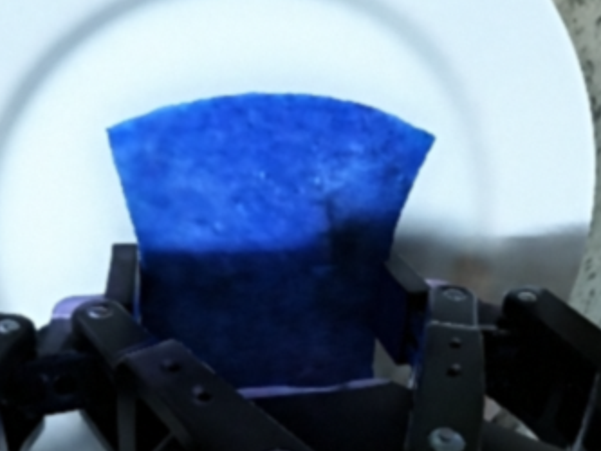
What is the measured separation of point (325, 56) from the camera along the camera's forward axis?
15.4 cm

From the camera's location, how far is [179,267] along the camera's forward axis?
14.4 centimetres

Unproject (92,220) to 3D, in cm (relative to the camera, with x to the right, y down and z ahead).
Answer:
(-5.6, -0.1, 15.4)

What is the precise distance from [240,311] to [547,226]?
10.1 centimetres

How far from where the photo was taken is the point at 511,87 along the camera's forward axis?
16.2cm

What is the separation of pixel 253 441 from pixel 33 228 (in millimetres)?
102

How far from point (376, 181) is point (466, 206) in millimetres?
47

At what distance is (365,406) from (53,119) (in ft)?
0.342

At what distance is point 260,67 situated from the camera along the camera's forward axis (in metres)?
0.151

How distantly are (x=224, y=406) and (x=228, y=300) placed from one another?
0.065 meters

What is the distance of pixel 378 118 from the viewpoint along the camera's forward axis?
14.4 cm

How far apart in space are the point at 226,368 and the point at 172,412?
0.075 m

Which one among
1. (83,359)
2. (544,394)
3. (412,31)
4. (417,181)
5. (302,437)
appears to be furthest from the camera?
(417,181)

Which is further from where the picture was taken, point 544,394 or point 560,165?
point 560,165

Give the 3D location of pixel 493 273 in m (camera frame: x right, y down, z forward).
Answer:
(0.063, 0.016, 0.186)

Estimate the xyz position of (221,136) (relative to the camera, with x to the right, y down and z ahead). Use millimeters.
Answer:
(-18, -21, 134)

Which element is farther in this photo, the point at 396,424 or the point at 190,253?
the point at 190,253

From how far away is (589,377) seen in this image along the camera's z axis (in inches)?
4.37

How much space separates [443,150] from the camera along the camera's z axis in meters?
0.174

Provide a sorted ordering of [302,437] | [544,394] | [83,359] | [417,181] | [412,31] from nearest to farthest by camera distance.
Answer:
[302,437] → [83,359] → [544,394] → [412,31] → [417,181]

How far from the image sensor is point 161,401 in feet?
0.288

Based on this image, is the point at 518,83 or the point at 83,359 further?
the point at 518,83

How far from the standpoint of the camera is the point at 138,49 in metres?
0.141
